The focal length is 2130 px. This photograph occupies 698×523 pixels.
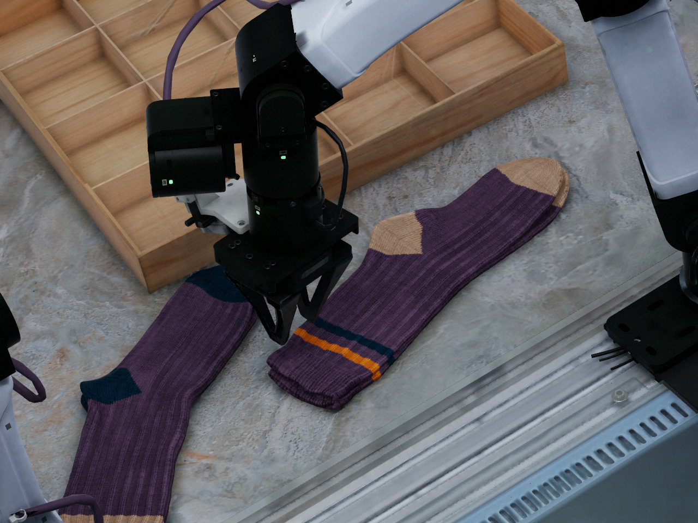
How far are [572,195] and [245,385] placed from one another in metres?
0.342

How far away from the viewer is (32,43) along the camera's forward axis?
2.170 m

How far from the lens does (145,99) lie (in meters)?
2.042

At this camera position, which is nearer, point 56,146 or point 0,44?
point 56,146

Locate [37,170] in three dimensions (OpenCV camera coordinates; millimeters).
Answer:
(-296, -86, 2029)

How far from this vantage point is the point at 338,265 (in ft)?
5.463

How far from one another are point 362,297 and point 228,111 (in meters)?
0.304

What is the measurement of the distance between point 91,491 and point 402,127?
451mm

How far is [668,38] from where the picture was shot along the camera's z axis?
5.043 ft

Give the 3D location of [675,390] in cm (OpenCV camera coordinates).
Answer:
(26.0, 10.3, 169.2)

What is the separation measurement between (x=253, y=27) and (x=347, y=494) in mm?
384

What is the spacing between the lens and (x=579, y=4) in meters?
1.479

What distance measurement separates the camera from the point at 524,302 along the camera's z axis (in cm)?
179.7

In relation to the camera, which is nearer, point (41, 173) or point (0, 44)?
point (41, 173)

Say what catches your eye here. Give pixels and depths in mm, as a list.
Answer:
- striped sock (349, 335): 1784 mm
- purple sock (561, 199): 1864 mm

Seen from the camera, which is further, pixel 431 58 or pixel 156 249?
pixel 431 58

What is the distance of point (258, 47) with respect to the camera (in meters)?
1.527

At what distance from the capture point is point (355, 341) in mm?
1776
